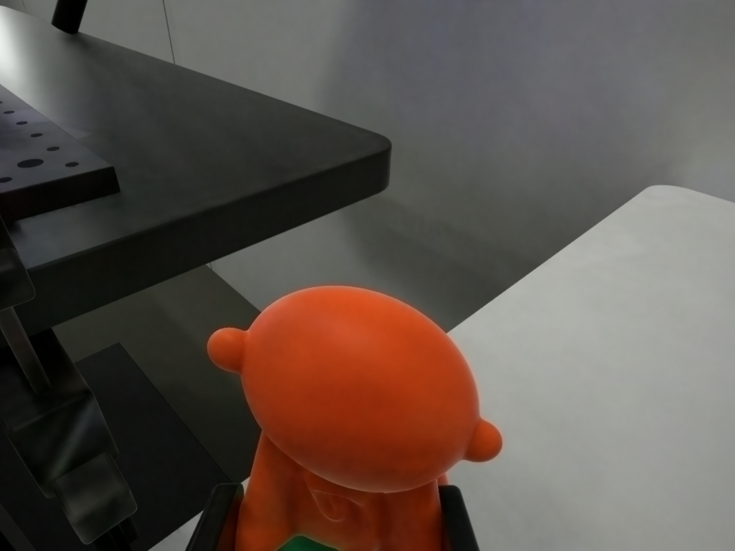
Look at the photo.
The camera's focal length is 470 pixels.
Measured from the camera, the orange toy seen at (337, 474) is 90 mm away.
Looking at pixel (685, 369) and pixel (169, 98), the camera sits closer to pixel (685, 369).
In this photo, of pixel (582, 246) and pixel (517, 313), the more distant one is pixel (582, 246).
